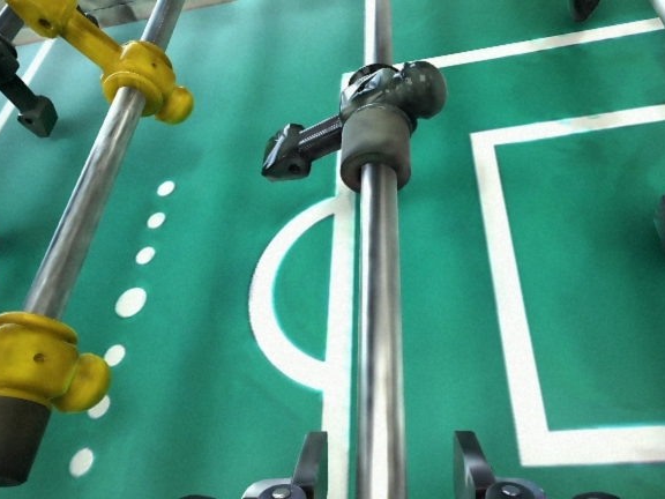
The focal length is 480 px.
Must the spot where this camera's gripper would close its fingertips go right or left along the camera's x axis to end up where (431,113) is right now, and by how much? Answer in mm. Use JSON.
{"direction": "right", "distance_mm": 26}

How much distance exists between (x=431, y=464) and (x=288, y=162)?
6.39 inches

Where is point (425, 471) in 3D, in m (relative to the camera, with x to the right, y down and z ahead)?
(0.042, 0.099, 0.213)

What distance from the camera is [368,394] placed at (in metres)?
0.155

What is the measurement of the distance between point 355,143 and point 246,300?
0.419 feet

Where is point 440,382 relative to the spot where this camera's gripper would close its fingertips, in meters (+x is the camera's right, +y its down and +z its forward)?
(0.033, -0.006, 0.069)

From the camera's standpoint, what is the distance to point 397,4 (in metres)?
0.420

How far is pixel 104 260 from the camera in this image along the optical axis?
34.2cm

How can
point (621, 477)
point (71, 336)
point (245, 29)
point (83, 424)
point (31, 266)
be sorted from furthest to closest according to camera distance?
1. point (245, 29)
2. point (31, 266)
3. point (83, 424)
4. point (71, 336)
5. point (621, 477)

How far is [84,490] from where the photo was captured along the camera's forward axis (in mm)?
255

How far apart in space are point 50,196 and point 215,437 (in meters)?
0.255

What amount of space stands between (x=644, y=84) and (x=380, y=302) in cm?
25.7

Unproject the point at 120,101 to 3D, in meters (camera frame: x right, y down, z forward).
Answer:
(-0.119, -0.084, 0.287)

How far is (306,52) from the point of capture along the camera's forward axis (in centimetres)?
41.5

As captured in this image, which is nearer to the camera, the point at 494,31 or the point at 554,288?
the point at 554,288

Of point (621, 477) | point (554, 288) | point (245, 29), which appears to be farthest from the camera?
point (245, 29)

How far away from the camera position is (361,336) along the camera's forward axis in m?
0.169

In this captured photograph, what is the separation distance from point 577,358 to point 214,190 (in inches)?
10.10

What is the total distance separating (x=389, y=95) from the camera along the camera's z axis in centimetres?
21.8

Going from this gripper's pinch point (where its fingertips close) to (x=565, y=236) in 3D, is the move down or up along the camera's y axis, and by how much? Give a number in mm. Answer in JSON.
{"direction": "up", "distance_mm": 78}

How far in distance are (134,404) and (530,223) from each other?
0.241 metres

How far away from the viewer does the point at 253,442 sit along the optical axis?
0.243 metres

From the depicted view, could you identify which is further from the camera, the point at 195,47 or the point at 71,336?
the point at 195,47

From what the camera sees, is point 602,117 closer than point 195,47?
Yes

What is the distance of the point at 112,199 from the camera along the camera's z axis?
1.232 feet

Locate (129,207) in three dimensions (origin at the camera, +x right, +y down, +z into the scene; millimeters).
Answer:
(-145, -31, 365)

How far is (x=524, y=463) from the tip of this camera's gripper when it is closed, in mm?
78
